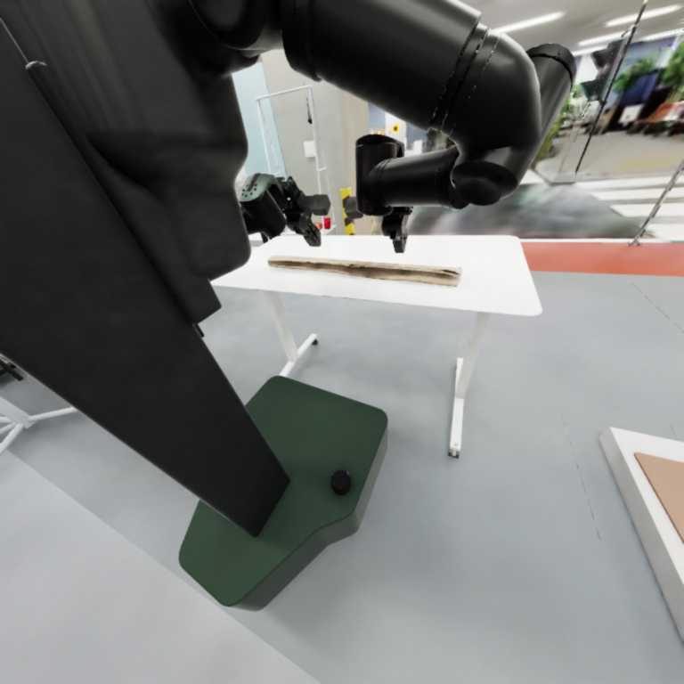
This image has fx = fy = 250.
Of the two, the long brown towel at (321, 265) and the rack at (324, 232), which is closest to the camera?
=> The long brown towel is in front.
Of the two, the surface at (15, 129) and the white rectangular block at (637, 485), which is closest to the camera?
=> The surface at (15, 129) is in front.
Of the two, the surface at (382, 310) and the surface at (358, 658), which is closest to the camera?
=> The surface at (358, 658) is in front.
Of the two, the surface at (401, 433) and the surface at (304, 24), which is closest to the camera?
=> The surface at (304, 24) is in front.
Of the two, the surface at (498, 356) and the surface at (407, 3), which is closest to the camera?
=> The surface at (407, 3) is in front.
